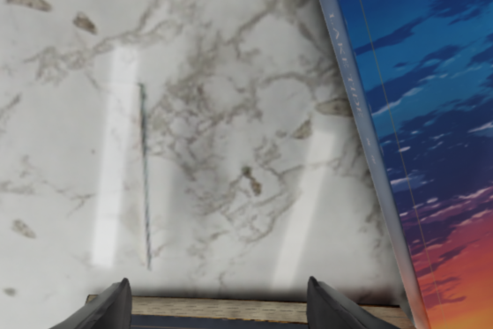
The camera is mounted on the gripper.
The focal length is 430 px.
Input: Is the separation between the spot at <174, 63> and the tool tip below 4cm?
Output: Nope
